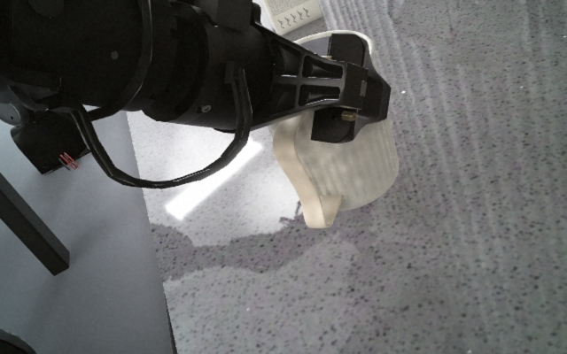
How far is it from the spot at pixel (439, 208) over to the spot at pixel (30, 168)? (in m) ~0.757 m
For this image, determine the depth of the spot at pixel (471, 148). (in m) The depth is 0.465 m.
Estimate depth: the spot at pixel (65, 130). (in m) Roughly 0.889 m.
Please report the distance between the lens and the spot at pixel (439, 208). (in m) Roughly 0.426 m.
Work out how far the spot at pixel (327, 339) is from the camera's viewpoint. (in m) The depth is 0.373 m.
